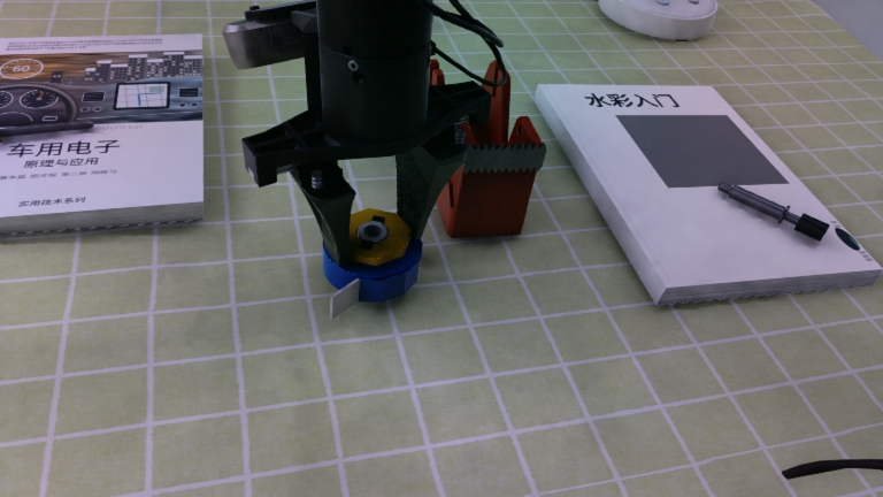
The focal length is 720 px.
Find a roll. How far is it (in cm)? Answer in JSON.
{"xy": [350, 288], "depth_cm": 42.9}
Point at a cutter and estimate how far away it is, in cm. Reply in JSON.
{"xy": [490, 162], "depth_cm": 46.9}
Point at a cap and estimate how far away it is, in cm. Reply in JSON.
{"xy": [392, 249], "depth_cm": 44.1}
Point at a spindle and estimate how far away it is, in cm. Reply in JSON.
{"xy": [812, 227], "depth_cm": 53.3}
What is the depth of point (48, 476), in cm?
35.0
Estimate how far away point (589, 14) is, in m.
0.835
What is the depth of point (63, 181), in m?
0.480
